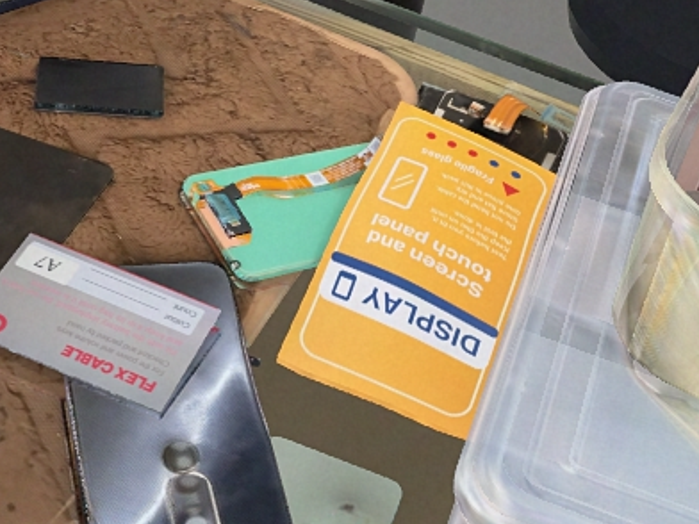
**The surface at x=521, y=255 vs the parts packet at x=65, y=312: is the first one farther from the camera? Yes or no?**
Yes.

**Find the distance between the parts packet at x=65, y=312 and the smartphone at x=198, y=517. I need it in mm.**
116 mm.

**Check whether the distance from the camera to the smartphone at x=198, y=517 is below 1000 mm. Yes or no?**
Yes.

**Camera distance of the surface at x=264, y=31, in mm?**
792 mm.

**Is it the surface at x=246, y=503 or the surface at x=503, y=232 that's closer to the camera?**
The surface at x=246, y=503.

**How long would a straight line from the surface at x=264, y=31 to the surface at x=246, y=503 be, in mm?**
338 mm.

